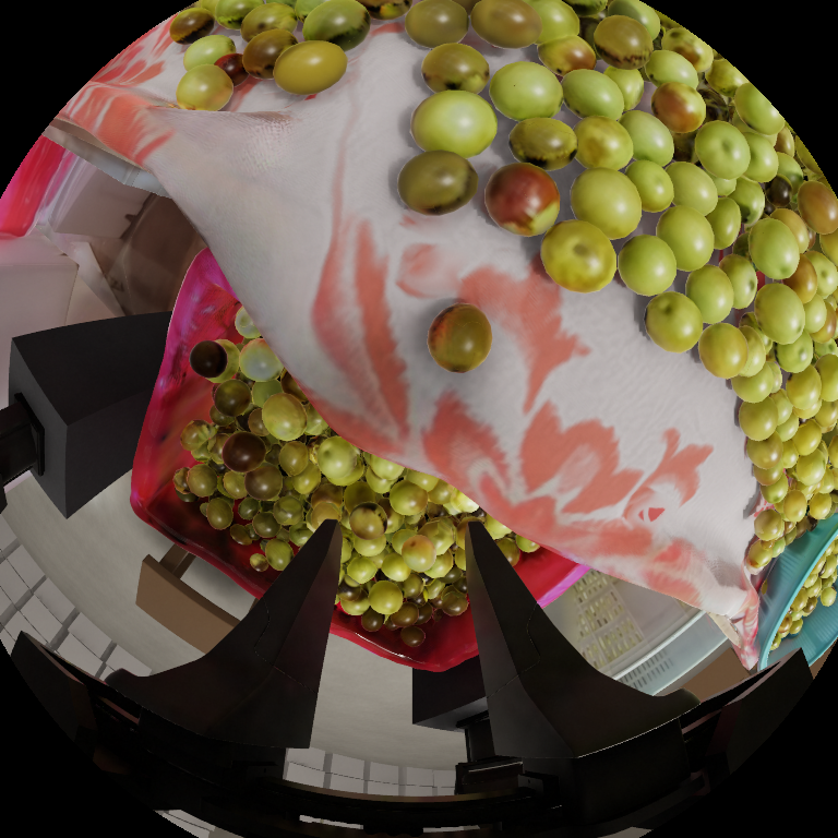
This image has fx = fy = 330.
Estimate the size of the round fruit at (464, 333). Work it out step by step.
Real size ≈ 2.7 cm
Endpoints: (436, 362), (484, 314)
Size in pixels = sqrt((484 - 436)^2 + (362 - 314)^2) = 68 px
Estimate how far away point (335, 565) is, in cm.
8.9
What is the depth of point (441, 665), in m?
0.302
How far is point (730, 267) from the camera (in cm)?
10.8
